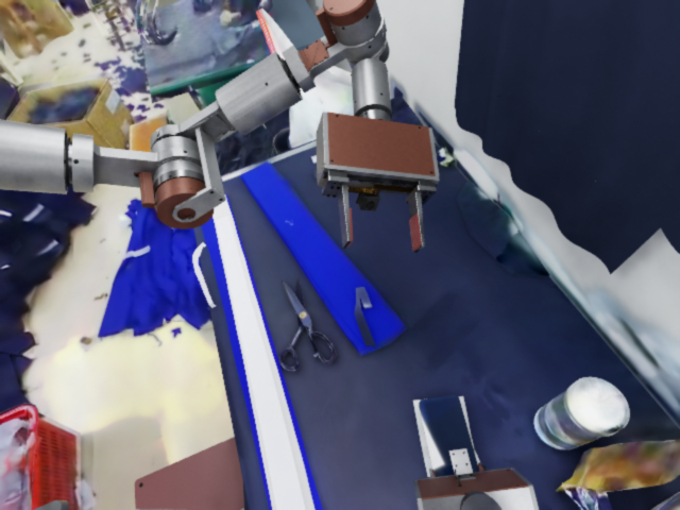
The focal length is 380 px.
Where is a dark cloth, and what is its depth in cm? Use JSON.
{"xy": [495, 230], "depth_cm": 92.6}
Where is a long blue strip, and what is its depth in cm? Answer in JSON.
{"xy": [210, 230], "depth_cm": 111.4}
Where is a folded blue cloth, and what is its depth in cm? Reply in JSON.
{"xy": [279, 208], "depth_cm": 110.5}
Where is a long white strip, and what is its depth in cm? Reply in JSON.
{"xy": [278, 438], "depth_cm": 76.4}
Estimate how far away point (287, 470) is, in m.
0.730
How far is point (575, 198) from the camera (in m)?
0.666
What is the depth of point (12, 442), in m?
1.303
